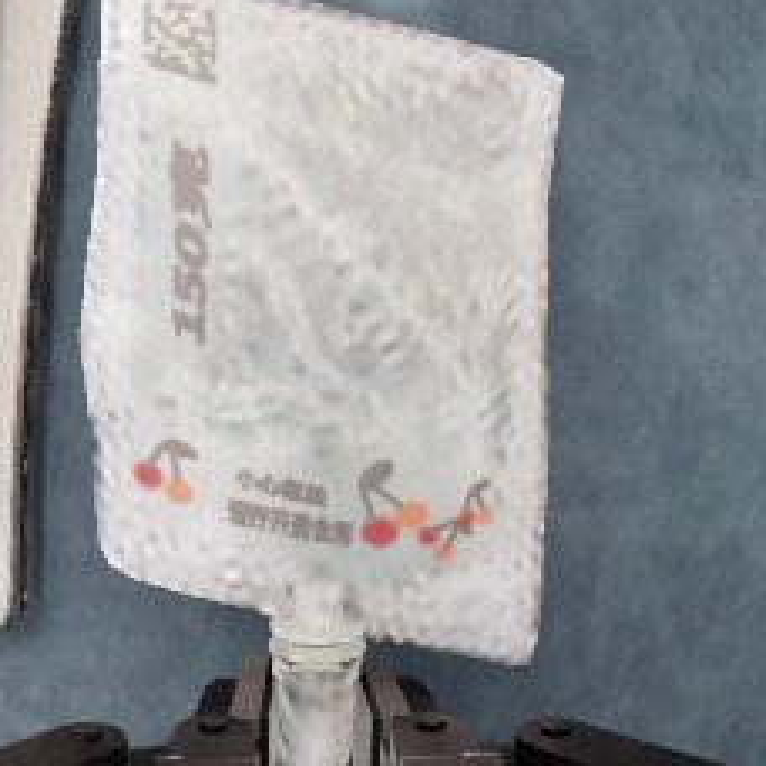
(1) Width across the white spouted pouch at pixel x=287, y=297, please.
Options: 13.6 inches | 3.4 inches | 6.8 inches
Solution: 3.4 inches
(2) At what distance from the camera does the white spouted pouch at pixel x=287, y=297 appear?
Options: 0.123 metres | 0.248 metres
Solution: 0.123 metres
